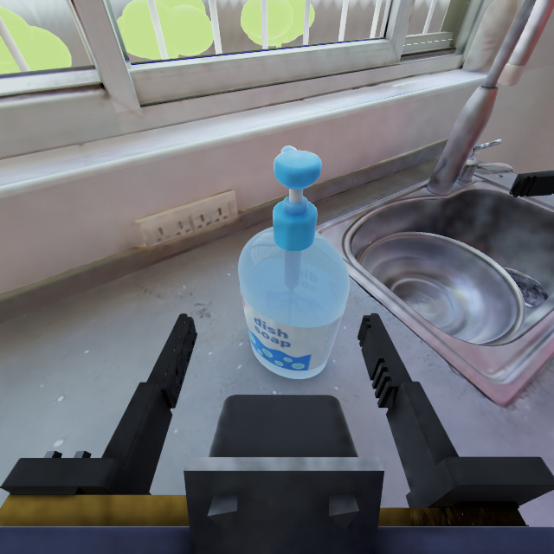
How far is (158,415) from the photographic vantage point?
0.096 metres

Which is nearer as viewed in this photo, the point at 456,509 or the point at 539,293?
the point at 456,509

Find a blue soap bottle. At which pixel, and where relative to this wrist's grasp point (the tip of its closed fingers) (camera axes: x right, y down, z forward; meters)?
[280,258], offset (0.002, -0.039, 0.086)

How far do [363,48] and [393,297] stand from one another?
0.581 meters

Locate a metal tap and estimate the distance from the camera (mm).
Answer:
(461, 134), 564 mm

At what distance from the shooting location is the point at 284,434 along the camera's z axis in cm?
4.3

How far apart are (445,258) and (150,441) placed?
0.773m

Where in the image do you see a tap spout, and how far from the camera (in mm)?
[526,32], 350 mm

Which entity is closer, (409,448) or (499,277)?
(409,448)

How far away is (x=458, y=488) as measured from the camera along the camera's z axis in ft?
0.221

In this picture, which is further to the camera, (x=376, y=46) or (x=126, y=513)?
(x=376, y=46)

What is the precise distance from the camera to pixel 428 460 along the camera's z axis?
0.255ft

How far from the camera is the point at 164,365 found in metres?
0.104

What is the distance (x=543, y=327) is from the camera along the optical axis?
40.4 cm

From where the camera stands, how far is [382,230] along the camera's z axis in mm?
671

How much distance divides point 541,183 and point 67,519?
310 mm

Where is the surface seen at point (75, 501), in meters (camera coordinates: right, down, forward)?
(-0.048, 0.054, 0.064)

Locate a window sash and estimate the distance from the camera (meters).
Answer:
(178,75), 0.454 meters

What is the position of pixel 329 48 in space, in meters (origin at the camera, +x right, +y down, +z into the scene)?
(0.112, -0.491, 0.568)

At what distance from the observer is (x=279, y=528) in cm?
3.8

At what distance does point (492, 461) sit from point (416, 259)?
72.4cm

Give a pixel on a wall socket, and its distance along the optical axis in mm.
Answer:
(175, 228), 484 mm
